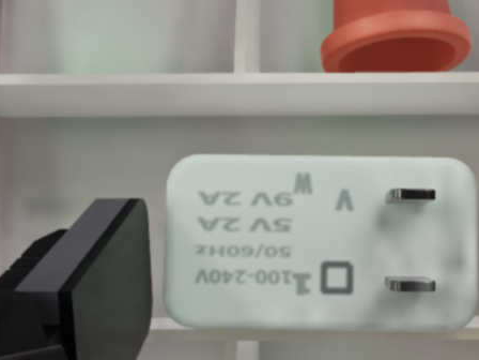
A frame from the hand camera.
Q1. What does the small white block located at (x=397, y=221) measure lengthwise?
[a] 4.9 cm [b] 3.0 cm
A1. a

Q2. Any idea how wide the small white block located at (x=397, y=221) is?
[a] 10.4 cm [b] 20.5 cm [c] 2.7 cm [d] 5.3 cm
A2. c

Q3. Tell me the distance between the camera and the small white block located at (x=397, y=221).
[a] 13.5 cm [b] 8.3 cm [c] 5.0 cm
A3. a

